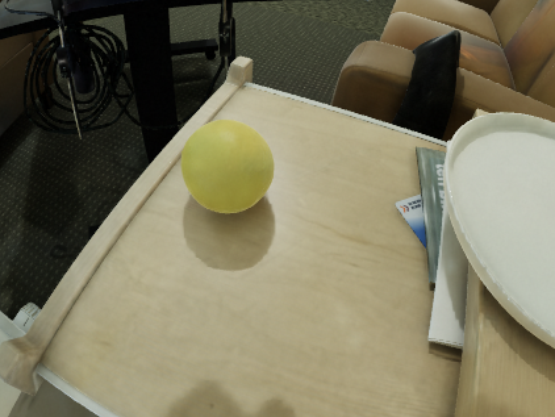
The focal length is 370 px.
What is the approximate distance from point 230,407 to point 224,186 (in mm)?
140

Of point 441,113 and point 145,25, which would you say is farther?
point 145,25

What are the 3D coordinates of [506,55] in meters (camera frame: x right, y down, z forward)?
(0.895, -0.590, 1.163)

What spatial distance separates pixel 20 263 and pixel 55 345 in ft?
3.320

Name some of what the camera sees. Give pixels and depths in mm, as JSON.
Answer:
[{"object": "grey-green flat rectangle", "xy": [432, 209], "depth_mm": 293}, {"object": "yellow lemon", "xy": [226, 158], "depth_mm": 244}]

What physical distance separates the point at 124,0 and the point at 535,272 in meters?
0.588

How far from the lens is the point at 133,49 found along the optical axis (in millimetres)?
582

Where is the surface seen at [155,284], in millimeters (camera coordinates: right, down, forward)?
(-85, 53, 245)

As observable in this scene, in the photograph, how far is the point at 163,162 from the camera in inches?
12.25

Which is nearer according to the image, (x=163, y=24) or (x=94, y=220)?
(x=163, y=24)

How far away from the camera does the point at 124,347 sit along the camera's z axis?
214mm

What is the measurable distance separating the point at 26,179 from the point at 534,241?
1.480m

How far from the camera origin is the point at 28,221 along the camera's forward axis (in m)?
1.065

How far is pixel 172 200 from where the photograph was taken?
0.955 ft

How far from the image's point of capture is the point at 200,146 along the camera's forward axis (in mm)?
250

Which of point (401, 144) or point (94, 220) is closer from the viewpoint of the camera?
point (401, 144)

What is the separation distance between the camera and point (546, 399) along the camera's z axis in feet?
0.528

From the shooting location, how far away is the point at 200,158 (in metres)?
0.247
